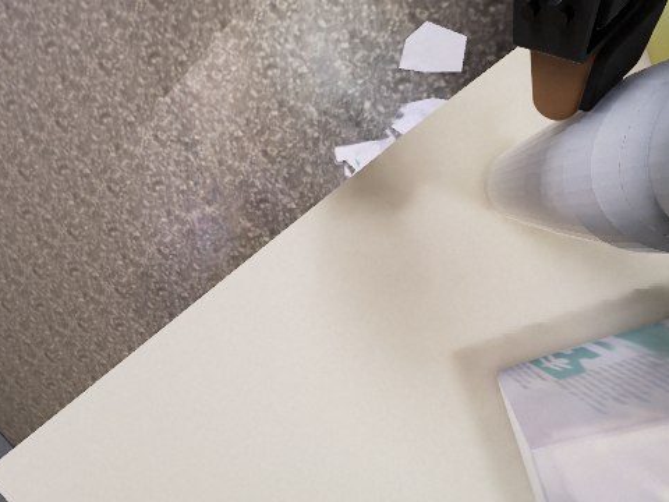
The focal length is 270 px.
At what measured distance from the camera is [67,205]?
50.05 inches

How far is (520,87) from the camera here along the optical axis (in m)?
0.194

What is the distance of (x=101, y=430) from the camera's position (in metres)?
0.435

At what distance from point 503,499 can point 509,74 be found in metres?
0.425

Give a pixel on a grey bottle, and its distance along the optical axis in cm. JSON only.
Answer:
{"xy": [563, 175], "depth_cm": 8.0}

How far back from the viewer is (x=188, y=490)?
411 mm

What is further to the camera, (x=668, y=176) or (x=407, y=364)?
(x=407, y=364)

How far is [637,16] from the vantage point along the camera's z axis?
0.056 metres

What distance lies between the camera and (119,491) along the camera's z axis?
0.455 m

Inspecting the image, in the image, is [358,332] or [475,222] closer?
[475,222]

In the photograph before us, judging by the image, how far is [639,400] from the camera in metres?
0.151

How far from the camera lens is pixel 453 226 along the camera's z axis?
23.1cm

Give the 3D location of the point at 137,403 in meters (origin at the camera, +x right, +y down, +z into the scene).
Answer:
(-0.251, 0.203, 0.402)

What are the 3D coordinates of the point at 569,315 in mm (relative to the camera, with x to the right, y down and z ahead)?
(217, 59, 214)

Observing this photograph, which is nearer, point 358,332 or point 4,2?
point 358,332

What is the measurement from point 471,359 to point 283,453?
0.263 metres

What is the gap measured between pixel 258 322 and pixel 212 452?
0.684 ft

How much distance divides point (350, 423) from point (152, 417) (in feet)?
0.896
